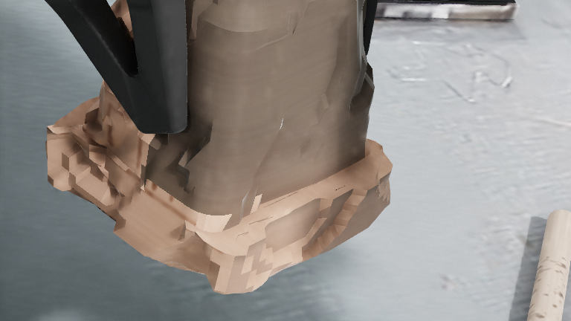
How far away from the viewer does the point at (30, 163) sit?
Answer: 48.1 cm.
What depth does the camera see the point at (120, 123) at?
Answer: 29.4 cm.
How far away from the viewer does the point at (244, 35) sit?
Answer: 26.4 cm.
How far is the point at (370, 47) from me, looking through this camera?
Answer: 60.9 cm.
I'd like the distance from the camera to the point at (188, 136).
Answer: 28.0 cm.
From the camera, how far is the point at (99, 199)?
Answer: 30.7 cm.
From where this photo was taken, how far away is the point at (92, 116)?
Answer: 30.4 cm.
